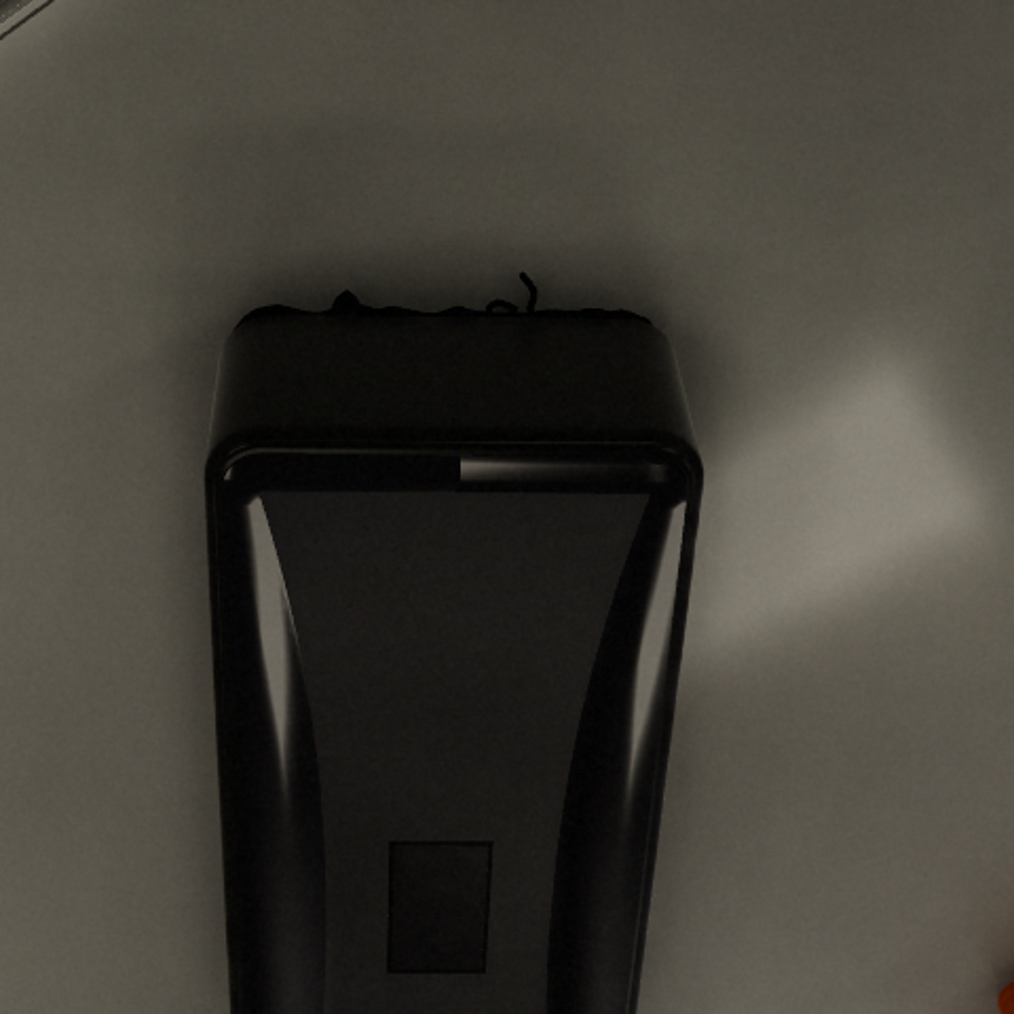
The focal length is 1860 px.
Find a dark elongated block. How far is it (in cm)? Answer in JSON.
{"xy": [486, 495], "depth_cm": 17.7}
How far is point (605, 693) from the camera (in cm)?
19.0
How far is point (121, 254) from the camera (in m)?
0.194
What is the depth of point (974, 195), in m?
0.190
